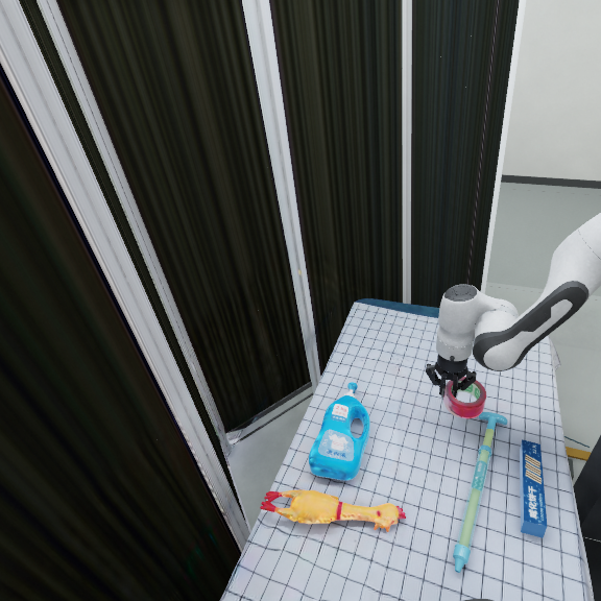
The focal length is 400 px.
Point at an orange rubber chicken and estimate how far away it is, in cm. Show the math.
Location: (302, 500)
Edge pixels: (261, 502), (405, 516)
Size in pixels = sqrt((405 - 261)^2 + (516 - 502)^2) = 145 px
Real size ≈ 33.9 cm
Depth = focal length * real size / size in pixels = 400 * 33.9 / 145 = 93.5 cm
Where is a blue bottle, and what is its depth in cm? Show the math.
Location: (333, 437)
Edge pixels: (329, 477), (355, 398)
Size in pixels = sqrt((355 - 329)^2 + (477 - 398)^2) = 83 px
Real size ≈ 22.3 cm
Depth = focal length * real size / size in pixels = 400 * 22.3 / 83 = 107.5 cm
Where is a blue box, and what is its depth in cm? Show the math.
Location: (531, 521)
Edge pixels: (531, 442), (534, 536)
Size in pixels = sqrt((534 - 531)^2 + (536 - 442)^2) = 94 px
Real size ≈ 21.3 cm
Depth = focal length * real size / size in pixels = 400 * 21.3 / 94 = 90.6 cm
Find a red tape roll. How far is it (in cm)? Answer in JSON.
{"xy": [456, 409], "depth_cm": 105.5}
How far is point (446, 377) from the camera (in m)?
1.045
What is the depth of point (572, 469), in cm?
174.3
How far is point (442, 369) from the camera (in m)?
1.043
